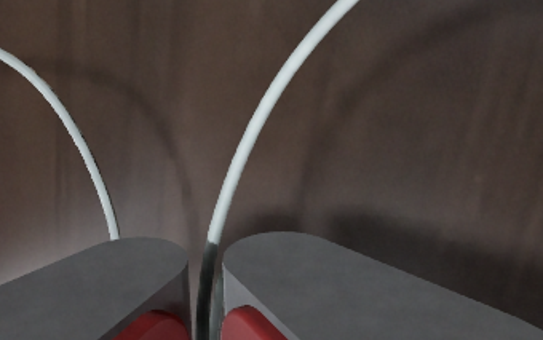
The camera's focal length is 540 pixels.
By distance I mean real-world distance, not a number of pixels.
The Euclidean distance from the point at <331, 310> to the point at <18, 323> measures 0.04 metres.
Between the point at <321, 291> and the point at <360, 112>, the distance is 0.09 metres.
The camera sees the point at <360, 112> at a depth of 0.15 metres.
